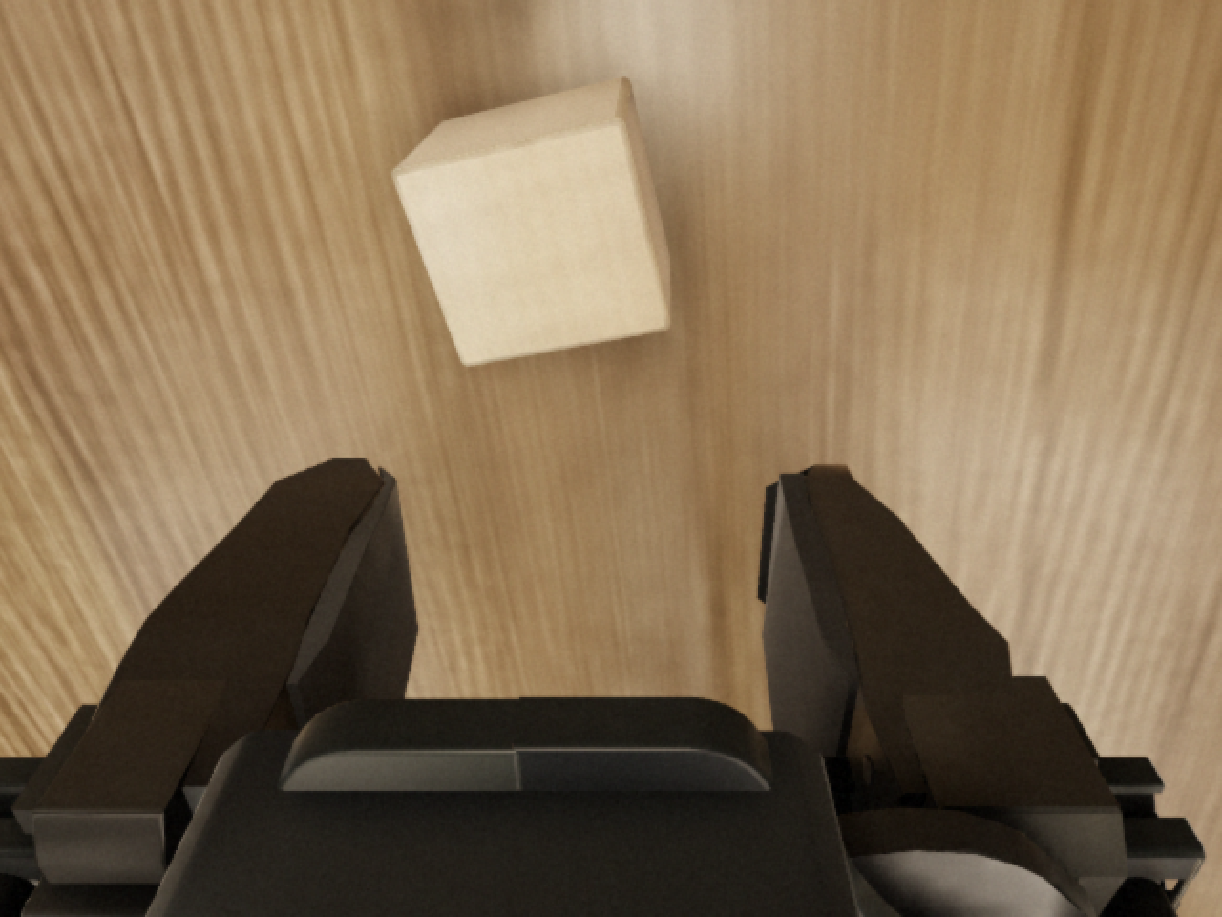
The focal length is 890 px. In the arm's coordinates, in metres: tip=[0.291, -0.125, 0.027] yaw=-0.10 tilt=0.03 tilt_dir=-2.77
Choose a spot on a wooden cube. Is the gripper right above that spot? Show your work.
Wooden cube: at (495, 199)
Spot straight below the gripper: (607, 355)
Error right in the image ~ -0.014 m
Error up in the image ~ 0.037 m
Image right, in the arm's axes = (cos(yaw), sin(yaw)) = (cos(-0.10), sin(-0.10)) = (0.995, -0.100)
Image up, in the arm's axes = (-sin(yaw), cos(yaw)) = (0.100, 0.995)
Move = error right * image right + error up * image up = -0.014 * (0.995, -0.100) + 0.037 * (0.100, 0.995) = (-0.010, 0.038) m
New position = tip + move = (0.291, -0.125) + (-0.010, 0.038) = (0.281, -0.087) m
Length of the move = sqrt((-0.010)**2 + 0.038**2) = 0.039 m
Lined up (within 0.02 m)? 0.039 >= 0.02, so no
